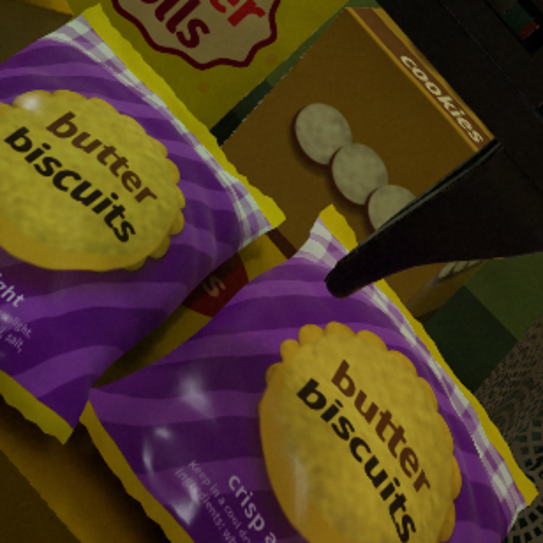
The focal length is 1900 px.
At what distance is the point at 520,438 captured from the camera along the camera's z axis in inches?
34.45

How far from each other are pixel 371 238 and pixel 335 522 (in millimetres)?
73

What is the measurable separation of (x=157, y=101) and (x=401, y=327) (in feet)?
0.282

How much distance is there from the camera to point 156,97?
491mm

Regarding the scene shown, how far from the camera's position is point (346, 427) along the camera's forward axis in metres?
0.419

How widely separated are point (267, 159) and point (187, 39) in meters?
0.115

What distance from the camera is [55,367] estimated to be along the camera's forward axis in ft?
1.212

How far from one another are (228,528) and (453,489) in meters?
0.083

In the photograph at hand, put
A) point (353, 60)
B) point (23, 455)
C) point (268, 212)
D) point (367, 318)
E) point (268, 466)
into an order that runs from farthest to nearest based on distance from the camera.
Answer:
point (353, 60), point (268, 212), point (367, 318), point (268, 466), point (23, 455)

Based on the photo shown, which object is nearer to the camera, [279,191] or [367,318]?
[367,318]

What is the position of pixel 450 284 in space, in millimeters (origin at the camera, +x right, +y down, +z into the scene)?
(84, 6, 896)

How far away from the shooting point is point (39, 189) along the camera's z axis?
39.4cm

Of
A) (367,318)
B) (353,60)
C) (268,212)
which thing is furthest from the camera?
(353,60)

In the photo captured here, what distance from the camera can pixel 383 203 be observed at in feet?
2.731

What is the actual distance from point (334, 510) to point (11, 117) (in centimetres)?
10.8

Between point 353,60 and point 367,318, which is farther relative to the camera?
point 353,60

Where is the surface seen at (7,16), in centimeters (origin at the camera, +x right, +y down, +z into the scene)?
(-8.4, -8.1, 60.4)

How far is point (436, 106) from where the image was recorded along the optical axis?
81.6cm

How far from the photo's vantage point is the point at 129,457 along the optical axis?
37.5 centimetres

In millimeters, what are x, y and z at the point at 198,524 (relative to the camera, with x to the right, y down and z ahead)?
(-14, 49, 371)

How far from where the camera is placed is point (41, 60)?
0.446 m

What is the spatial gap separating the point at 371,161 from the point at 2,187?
45.7 cm

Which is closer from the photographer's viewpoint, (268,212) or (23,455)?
(23,455)
